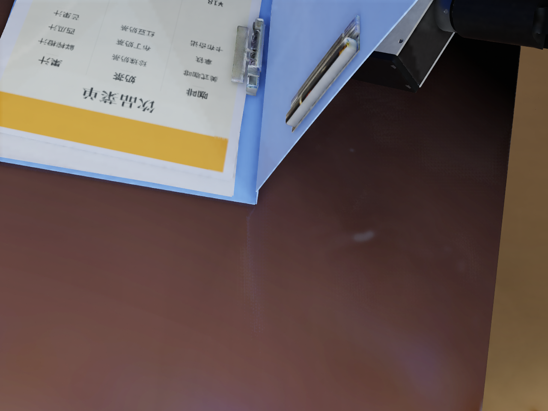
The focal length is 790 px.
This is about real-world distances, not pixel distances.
Kindly provide the distance between pixel (278, 395) and pixel (12, 269).
Answer:
21.8 cm
What is the depth value of pixel (173, 311)?
Answer:
59.5 cm
How far would I have to move to get from pixel (166, 396) to pixel (264, 265) in a straight line?
Answer:
13.3 cm
Find the distance between pixel (264, 265) and the camera.
Answer:
63.3 cm
Depth to pixel (12, 269), please.
Answer:
58.6 cm
quick check: pixel (196, 379) or pixel (187, 165) closer to cam?
Answer:
pixel (196, 379)
Is pixel (166, 396) more than 30 cm from where the picture was taken?
Answer:
yep
What's the distance to pixel (278, 395) from the camera position?
Answer:
57.7 cm
